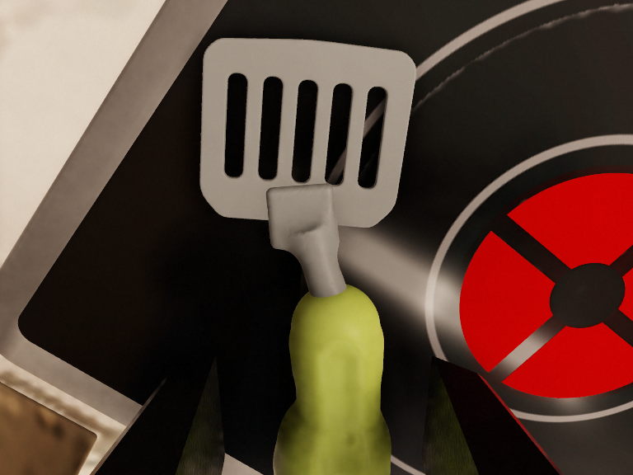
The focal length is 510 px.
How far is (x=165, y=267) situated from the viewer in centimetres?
9.7

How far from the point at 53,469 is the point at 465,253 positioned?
92 mm

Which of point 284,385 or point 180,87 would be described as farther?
point 284,385

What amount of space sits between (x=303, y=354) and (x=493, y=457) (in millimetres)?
33

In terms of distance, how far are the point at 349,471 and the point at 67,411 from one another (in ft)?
0.211

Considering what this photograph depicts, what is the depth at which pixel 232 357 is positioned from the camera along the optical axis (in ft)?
0.346

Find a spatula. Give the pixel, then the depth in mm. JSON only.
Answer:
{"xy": [337, 402], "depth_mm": 89}

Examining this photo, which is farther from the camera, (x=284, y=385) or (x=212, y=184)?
(x=284, y=385)

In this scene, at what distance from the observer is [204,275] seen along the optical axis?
0.098 m

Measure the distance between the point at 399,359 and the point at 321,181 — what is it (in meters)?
0.043

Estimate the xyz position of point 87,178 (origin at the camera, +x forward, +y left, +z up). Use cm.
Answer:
(9.0, 4.0, 1.0)

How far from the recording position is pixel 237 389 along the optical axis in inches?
4.28

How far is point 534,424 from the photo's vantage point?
0.112 meters

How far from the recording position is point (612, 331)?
0.103 metres

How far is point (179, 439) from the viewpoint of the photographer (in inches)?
2.95

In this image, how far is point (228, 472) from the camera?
0.117 metres

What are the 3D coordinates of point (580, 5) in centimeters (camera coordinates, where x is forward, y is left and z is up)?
(8.0, -4.1, 3.6)

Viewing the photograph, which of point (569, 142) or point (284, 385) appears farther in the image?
point (284, 385)
